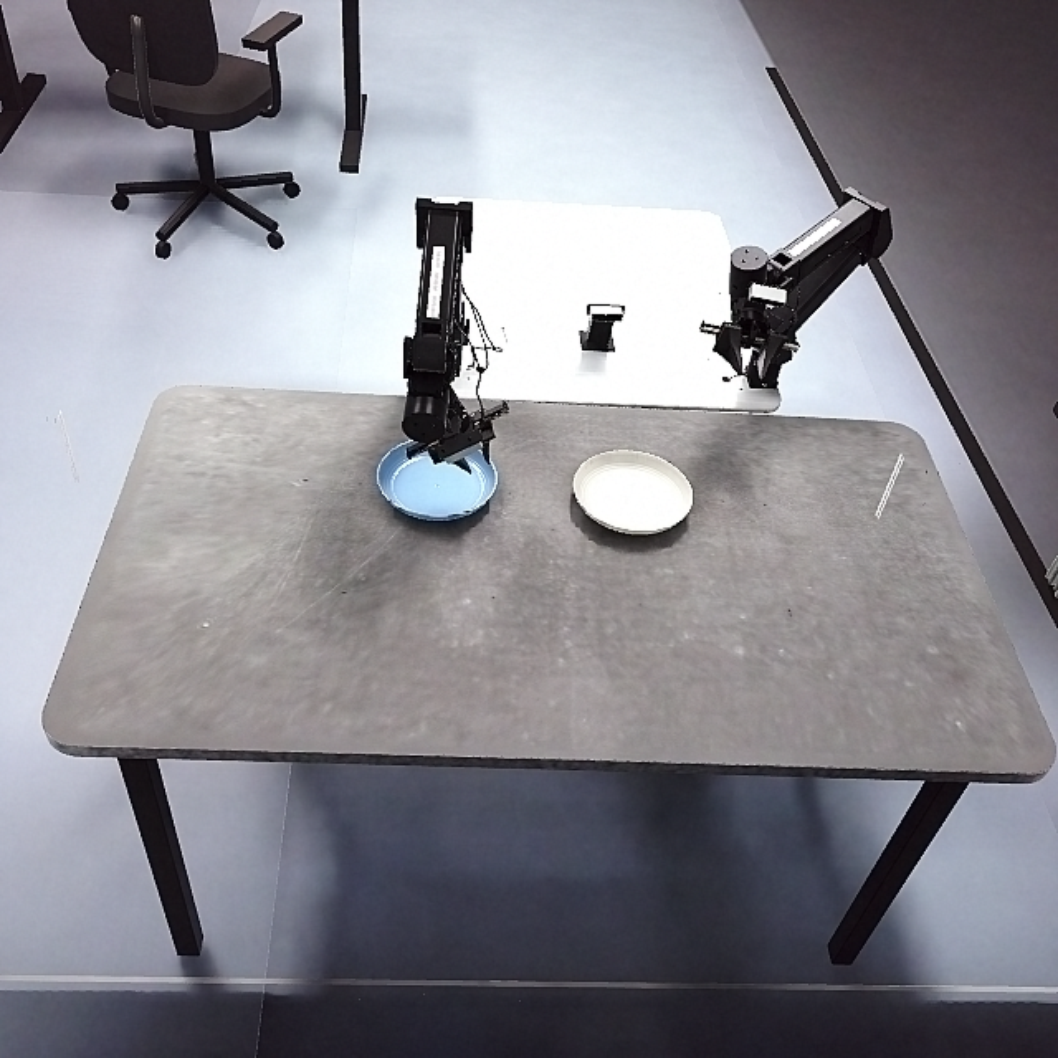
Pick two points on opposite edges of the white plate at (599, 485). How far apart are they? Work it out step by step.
True size ≈ 19.5 cm
Edge pixels: (575, 492), (692, 492)
Size in the image = 692 − 575 = 117 px
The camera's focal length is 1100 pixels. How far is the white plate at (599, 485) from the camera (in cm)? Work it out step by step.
Distance = focal length × true size / size in the image = 1100 × 19.5 / 117 = 183.3 cm
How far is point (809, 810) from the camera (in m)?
2.303
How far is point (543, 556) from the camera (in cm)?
171.8
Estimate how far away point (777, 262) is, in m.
1.914
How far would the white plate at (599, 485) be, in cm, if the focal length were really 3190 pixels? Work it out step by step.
Distance = focal length × true size / size in the image = 3190 × 19.5 / 117 = 531.7 cm
